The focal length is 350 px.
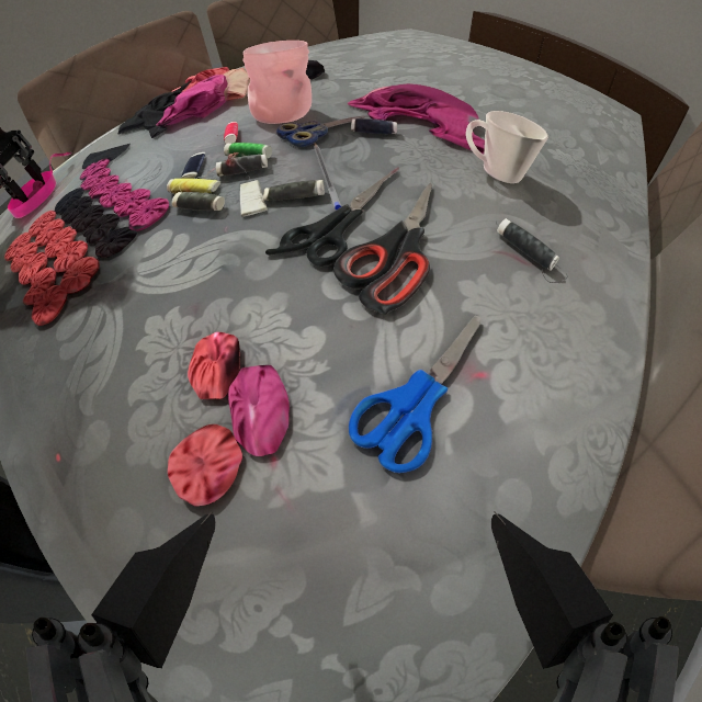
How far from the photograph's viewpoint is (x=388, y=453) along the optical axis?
0.20m

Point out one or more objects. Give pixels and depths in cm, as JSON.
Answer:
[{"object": "magenta rosette", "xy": [257, 388], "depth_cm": 21.7}, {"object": "black handled scissors", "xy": [337, 227], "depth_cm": 29.3}, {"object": "blue handled scissors", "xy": [399, 433], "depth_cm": 20.5}, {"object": "coral rosette", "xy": [216, 381], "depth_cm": 22.0}, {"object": "pink jar", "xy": [282, 66], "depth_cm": 33.8}]

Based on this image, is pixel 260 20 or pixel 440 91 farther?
pixel 260 20

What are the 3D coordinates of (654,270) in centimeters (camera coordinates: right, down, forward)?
(40.7, -10.8, 34.0)

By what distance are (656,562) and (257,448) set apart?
0.26 m

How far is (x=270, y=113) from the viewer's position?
0.40 m

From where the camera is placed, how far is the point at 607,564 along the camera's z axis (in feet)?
0.55

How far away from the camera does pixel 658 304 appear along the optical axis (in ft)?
0.97

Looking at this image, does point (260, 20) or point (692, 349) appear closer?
point (692, 349)

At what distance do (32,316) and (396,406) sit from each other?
0.36 m

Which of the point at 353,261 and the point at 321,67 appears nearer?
the point at 353,261

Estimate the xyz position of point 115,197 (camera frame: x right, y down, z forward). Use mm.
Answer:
(-289, -188, 336)

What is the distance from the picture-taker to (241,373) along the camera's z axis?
0.22m

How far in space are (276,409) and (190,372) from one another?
70mm

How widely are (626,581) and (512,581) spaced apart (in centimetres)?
16.7

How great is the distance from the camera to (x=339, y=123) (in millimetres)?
406

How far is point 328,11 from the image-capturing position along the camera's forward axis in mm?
720

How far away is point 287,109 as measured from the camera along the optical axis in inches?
15.43
